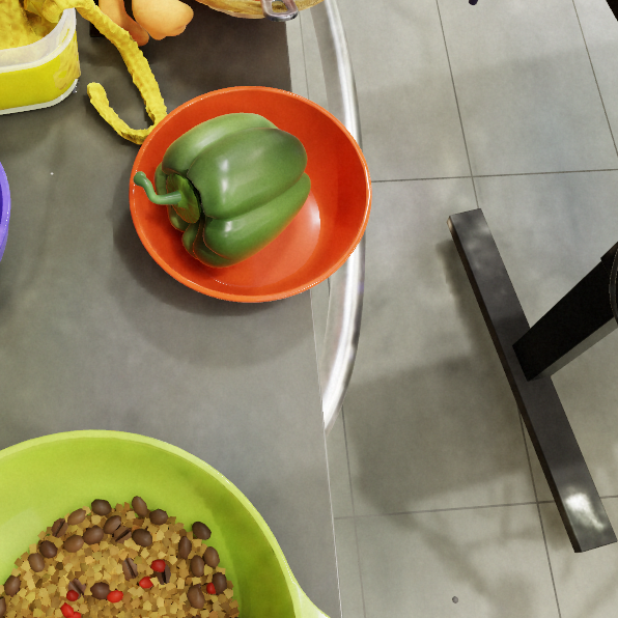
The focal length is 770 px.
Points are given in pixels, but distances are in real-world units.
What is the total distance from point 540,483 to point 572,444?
104 mm

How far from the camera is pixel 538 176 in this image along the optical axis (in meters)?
1.496

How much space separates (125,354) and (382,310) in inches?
37.93

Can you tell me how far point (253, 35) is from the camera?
1.736ft

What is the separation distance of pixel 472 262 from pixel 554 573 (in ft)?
1.667

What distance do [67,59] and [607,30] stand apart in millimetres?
1471

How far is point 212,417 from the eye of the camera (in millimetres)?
442

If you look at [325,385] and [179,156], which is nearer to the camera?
[179,156]

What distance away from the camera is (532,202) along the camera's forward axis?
147.6 centimetres

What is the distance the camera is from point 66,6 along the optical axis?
43.6cm

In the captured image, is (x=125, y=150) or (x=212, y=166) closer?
(x=212, y=166)

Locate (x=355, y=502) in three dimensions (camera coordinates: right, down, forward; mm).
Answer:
(73, 308, 1274)

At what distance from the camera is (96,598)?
39.5 centimetres

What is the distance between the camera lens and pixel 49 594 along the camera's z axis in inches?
15.45

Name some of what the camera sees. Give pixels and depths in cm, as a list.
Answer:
- translucent plastic container [9, 81]: 45.4 cm
- green bell pepper [236, 212]: 41.0 cm
- grains [145, 593]: 39.4 cm

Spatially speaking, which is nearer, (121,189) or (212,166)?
(212,166)

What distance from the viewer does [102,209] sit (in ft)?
1.567

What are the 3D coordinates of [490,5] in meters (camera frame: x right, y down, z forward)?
(0.393, -0.656, 1.626)
